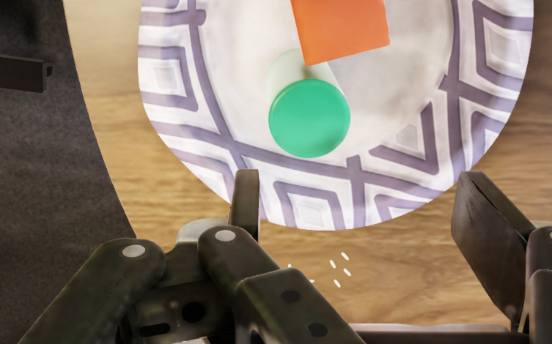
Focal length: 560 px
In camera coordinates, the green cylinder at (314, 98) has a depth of 19 centimeters.
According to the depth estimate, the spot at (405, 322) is 31 centimeters from the camera.
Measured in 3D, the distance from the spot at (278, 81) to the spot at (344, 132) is 3 centimeters.
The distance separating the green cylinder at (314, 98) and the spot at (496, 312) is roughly 19 centimeters.
